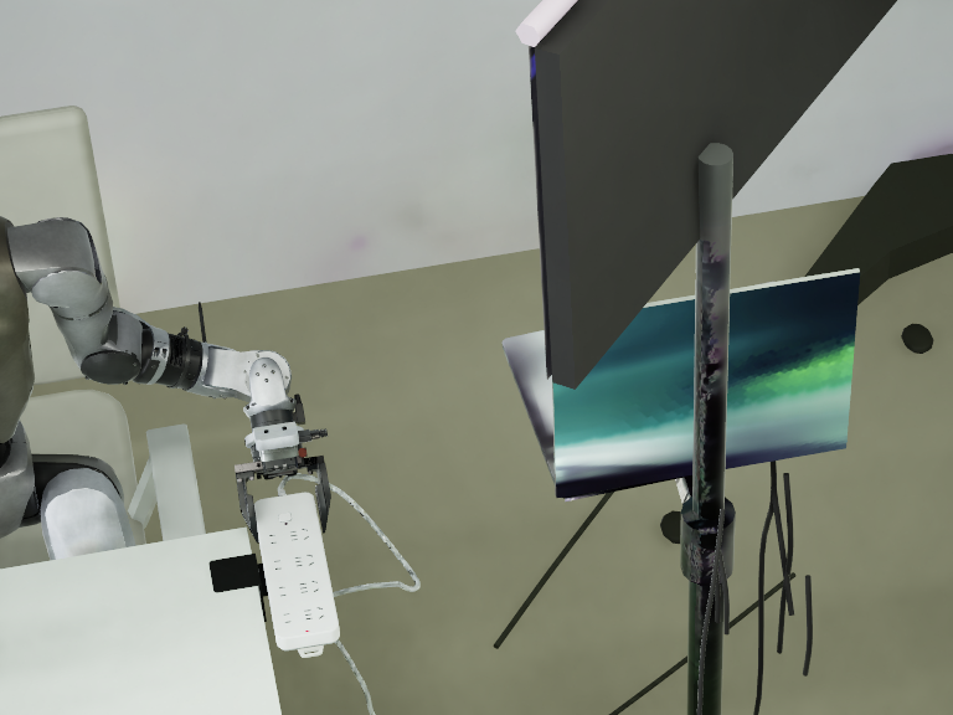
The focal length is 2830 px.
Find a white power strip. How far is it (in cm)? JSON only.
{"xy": [288, 521], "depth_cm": 315.0}
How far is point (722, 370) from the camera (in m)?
2.841
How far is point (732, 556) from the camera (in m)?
3.034
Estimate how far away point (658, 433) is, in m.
2.981
